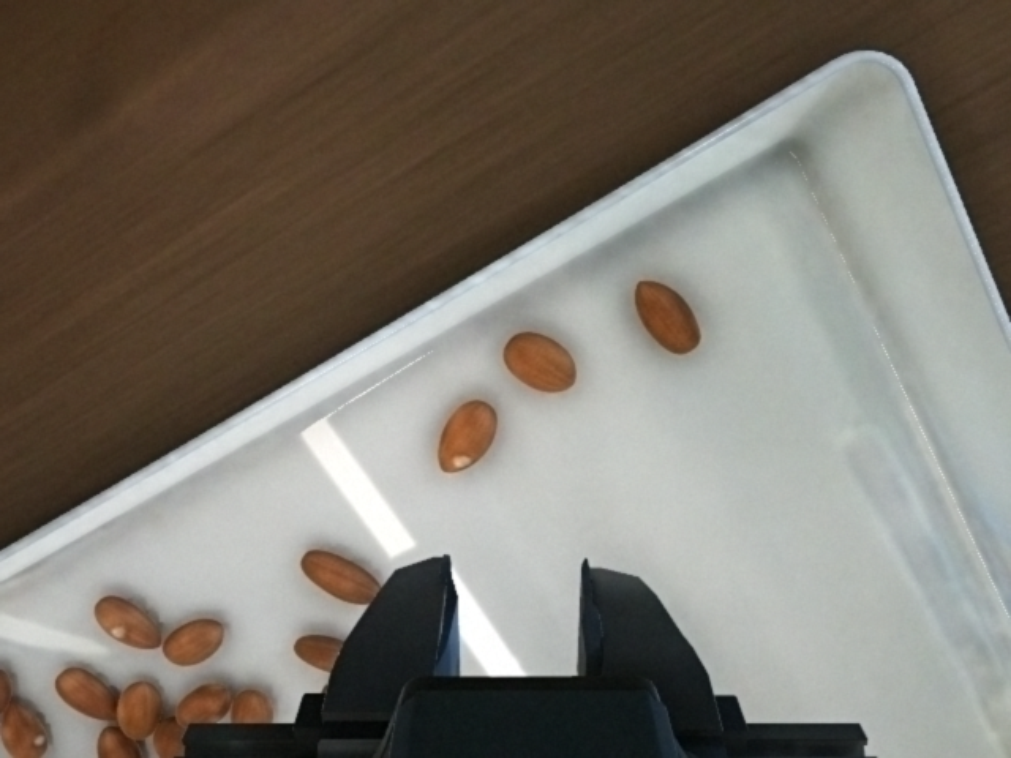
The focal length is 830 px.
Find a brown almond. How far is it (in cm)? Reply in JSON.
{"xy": [343, 585], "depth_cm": 22.1}
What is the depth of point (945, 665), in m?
0.23
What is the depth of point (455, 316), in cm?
18.6
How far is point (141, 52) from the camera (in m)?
0.18
